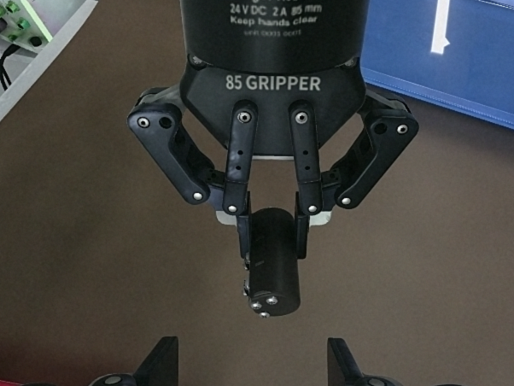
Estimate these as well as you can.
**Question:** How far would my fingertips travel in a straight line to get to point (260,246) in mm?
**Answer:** ~80mm

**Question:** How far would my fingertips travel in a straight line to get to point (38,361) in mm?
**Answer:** ~267mm

